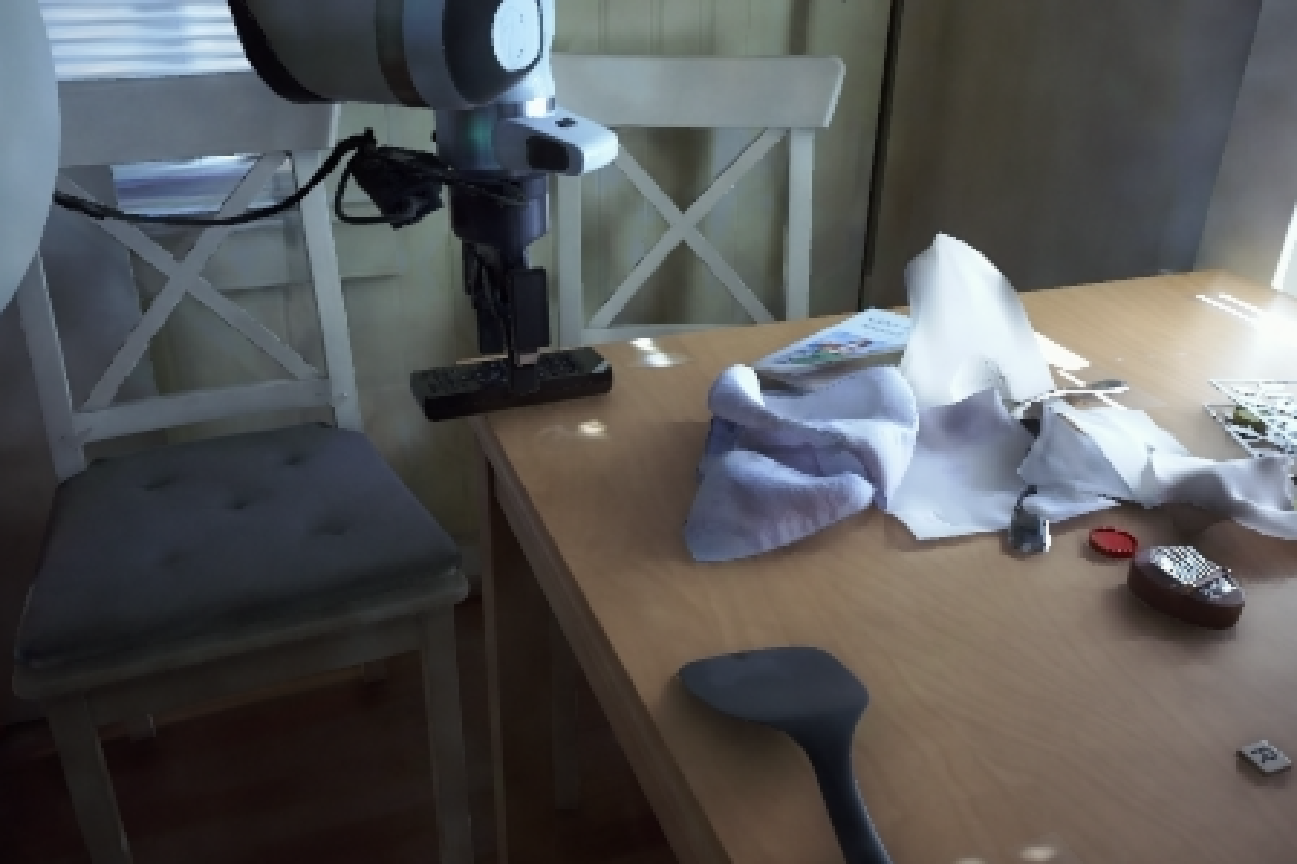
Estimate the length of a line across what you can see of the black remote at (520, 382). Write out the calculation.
Physical size ≈ 16.2 cm
Edges: (413, 398), (612, 369)
Apparent size = √((612 − 413)² + (398 − 369)²) = 201 px
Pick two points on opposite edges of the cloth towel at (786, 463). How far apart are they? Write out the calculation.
Physical size ≈ 15.0 cm
Edges: (699, 463), (909, 463)
Apparent size = 909 − 699 = 210 px
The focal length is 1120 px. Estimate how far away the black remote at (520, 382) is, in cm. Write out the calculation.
Depth = focal length × physical size / apparent size = 1120 × 16.2 / 201 = 90.3 cm
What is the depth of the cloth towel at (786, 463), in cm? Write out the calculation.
Depth = focal length × physical size / apparent size = 1120 × 15.0 / 210 = 80.0 cm
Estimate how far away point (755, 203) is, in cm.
182.9
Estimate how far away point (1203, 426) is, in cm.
91.8
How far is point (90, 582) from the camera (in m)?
1.13
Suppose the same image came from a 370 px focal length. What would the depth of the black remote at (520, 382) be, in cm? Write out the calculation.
Depth = focal length × physical size / apparent size = 370 × 16.2 / 201 = 29.8 cm
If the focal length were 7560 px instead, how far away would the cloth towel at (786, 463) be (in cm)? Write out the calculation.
Depth = focal length × physical size / apparent size = 7560 × 15.0 / 210 = 540.0 cm
